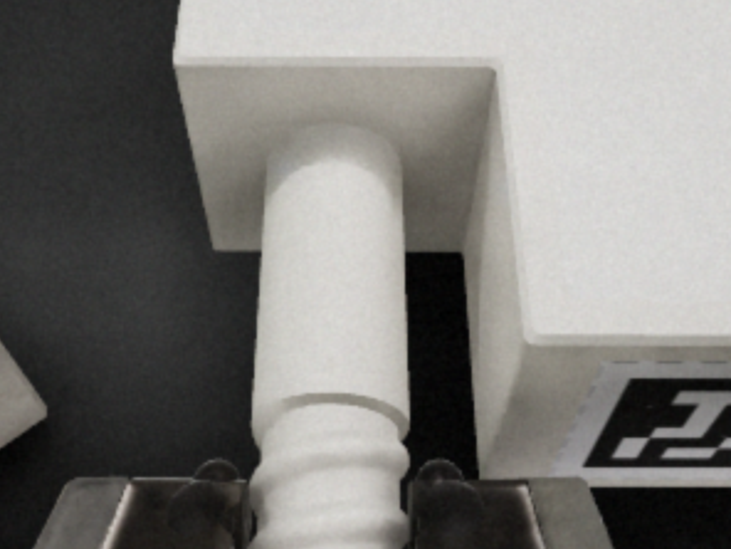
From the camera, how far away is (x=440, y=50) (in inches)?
3.59

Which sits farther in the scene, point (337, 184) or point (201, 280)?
point (201, 280)

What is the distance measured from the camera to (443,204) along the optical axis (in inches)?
4.26

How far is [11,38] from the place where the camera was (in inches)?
6.42

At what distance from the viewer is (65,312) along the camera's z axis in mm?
135

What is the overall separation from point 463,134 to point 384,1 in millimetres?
15

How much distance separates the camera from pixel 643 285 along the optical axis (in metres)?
0.077

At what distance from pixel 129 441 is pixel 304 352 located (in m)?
0.051

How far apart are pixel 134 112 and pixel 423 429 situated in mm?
71

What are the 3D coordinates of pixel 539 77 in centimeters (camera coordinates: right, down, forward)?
(1.6, -1.8, 9.0)

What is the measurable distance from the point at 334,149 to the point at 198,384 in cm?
4.7

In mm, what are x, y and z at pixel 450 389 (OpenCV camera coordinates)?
(11, 16, 129)

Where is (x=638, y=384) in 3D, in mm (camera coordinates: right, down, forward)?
(23, 9, 79)

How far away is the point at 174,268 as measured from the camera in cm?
13.9

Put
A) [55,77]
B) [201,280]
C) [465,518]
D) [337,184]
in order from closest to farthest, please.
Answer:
[465,518], [337,184], [201,280], [55,77]

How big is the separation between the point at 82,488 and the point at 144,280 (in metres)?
0.065

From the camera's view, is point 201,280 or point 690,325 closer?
point 690,325

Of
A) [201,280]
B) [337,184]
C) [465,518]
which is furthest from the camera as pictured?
[201,280]

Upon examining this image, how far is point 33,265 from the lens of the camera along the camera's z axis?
0.139 metres

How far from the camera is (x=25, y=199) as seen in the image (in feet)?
0.477

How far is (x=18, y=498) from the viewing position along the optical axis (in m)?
0.120
